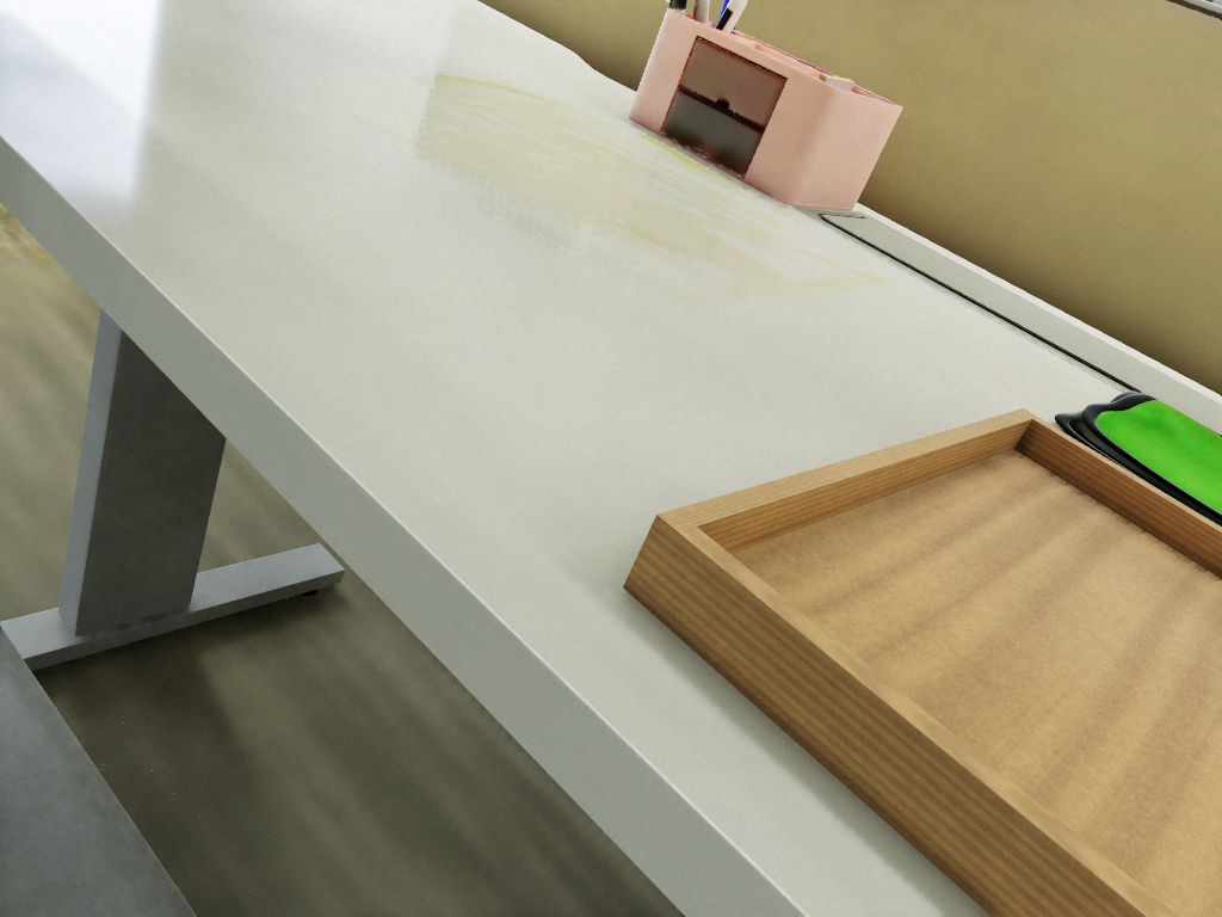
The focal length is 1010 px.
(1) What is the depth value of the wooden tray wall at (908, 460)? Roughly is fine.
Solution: Estimated at 37 centimeters.
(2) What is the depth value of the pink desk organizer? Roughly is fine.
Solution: Estimated at 82 centimeters.
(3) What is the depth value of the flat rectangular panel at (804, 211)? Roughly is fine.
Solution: Estimated at 85 centimeters.
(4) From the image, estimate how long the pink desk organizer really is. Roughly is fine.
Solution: around 23 centimeters
